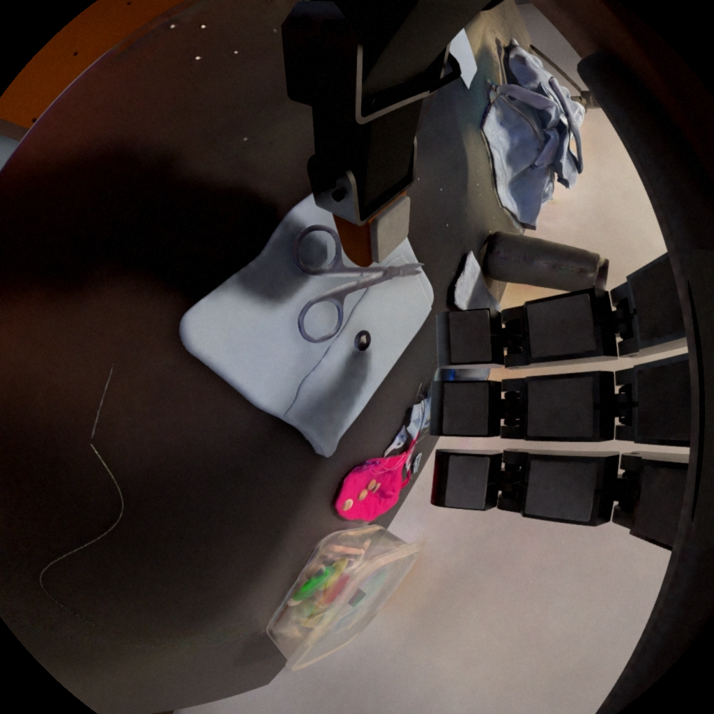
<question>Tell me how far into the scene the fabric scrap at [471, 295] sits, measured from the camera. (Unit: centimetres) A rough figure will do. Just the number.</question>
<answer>27</answer>
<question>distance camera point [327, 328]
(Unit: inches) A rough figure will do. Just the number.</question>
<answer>6</answer>
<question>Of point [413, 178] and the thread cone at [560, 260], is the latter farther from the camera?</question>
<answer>yep</answer>
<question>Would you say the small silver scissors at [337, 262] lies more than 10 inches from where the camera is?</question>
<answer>nope</answer>
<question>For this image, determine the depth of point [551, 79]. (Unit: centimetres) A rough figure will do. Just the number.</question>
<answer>17</answer>
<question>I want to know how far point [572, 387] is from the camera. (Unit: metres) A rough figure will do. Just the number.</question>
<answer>0.11</answer>
